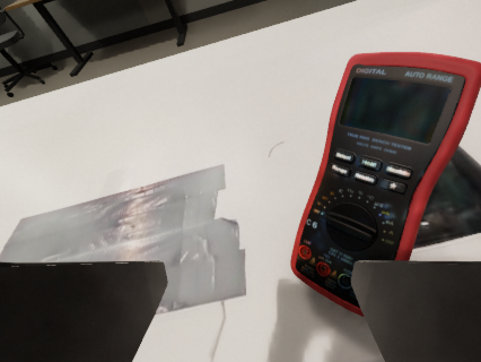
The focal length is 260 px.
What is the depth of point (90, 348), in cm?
6.0
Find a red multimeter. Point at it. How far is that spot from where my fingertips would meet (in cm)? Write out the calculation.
Where the fingertips would meet: pixel (259, 271), depth ≈ 10.3 cm
Red multimeter: pixel (405, 144), depth ≈ 15.8 cm
Forward = object depth − fingertip depth = 15.8 − 10.3 = 5.5 cm
Right of the fingertips ≈ 8.9 cm
Down from the fingertips ≈ -5.8 cm
Total distance = √(forward² + right² + down²) = √(5.5² + 8.9² + (-5.8)²) = 12.0 cm
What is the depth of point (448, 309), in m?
0.052
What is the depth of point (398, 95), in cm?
15.9
